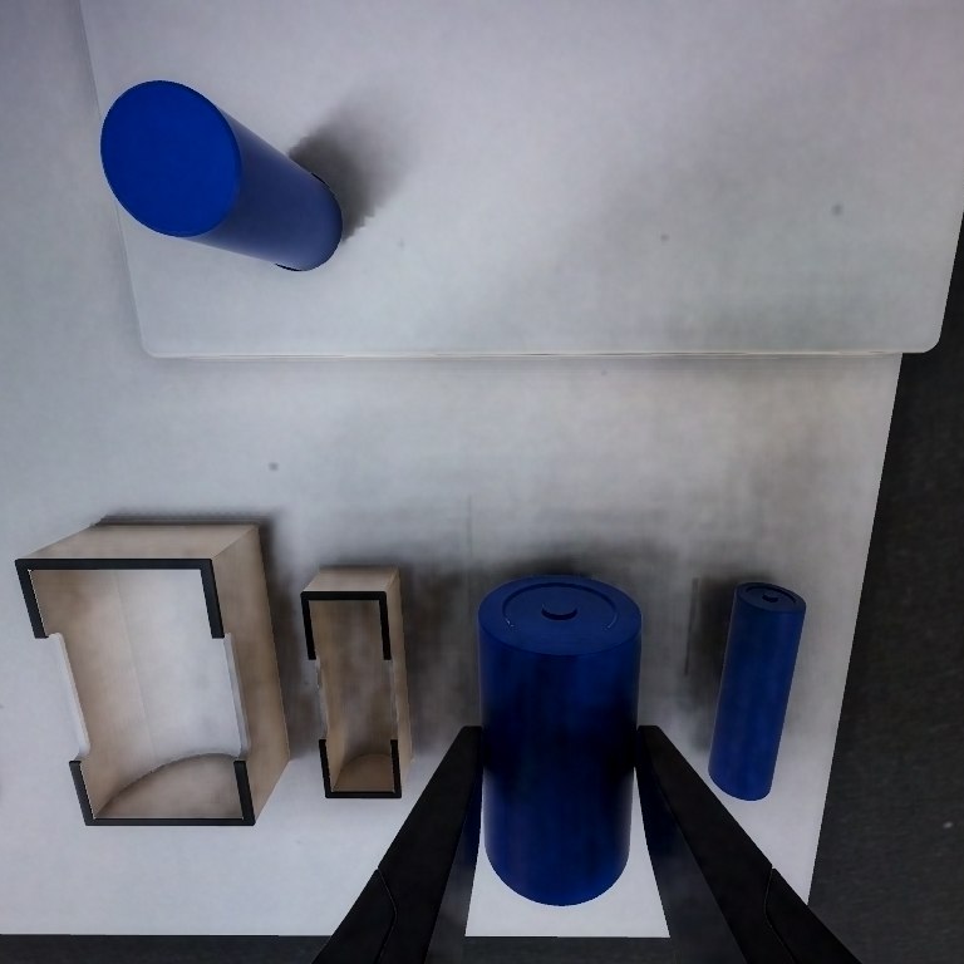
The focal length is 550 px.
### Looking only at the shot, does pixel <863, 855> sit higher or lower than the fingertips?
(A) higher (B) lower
(B) lower

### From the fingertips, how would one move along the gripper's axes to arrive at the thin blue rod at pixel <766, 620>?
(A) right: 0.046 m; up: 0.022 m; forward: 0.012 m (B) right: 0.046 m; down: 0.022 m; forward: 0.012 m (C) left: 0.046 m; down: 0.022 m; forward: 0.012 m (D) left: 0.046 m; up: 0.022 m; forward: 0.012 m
(A) right: 0.046 m; up: 0.022 m; forward: 0.012 m

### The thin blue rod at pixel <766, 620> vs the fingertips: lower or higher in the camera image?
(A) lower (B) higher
(B) higher

